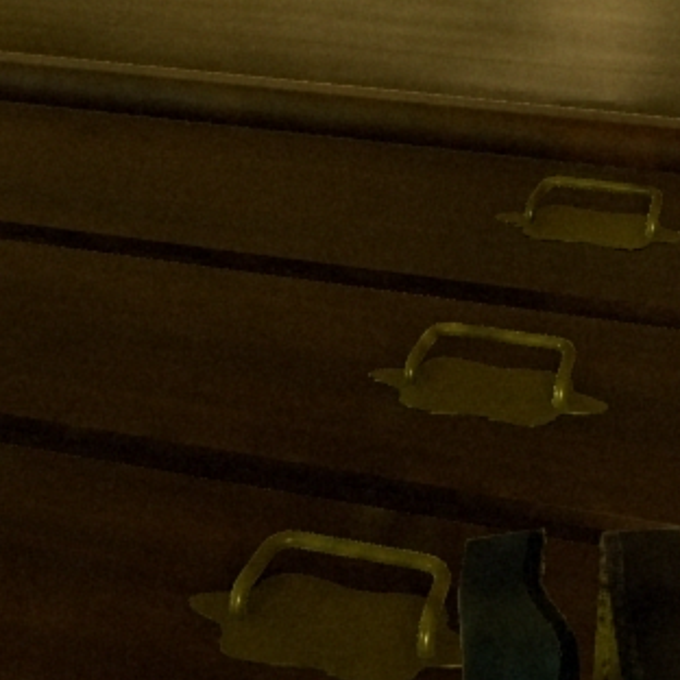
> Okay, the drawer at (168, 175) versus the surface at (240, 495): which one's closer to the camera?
The surface at (240, 495).
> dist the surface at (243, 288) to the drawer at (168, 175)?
Approx. 14.9 centimeters.
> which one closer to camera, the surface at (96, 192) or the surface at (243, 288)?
The surface at (243, 288).
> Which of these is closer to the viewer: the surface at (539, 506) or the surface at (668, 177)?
The surface at (539, 506).
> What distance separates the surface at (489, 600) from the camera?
Approx. 12.4 centimeters.
